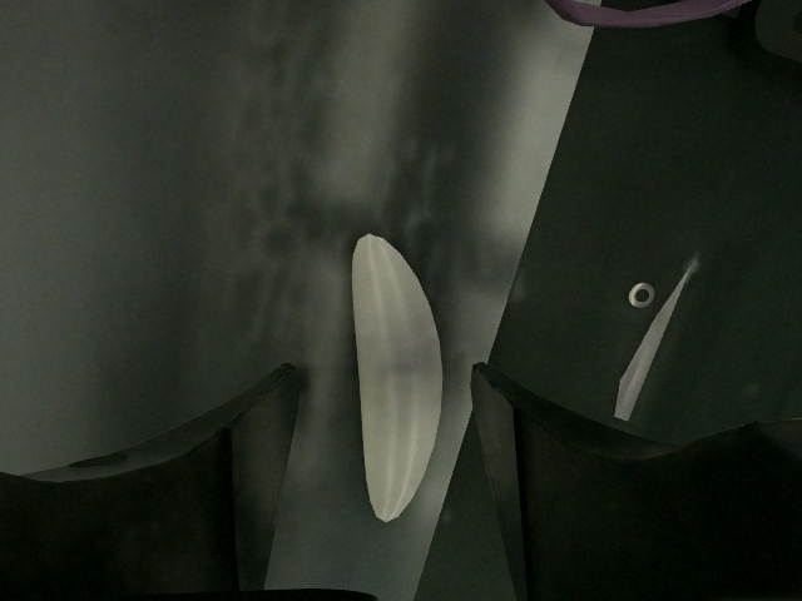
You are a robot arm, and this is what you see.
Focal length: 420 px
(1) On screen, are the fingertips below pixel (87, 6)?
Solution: Yes
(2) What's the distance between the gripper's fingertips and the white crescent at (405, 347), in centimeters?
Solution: 1.2cm
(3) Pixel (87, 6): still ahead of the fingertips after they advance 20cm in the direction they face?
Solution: No
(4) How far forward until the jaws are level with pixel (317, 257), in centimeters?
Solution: 3.5cm
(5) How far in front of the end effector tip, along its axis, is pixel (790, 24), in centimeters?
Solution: 6.2cm
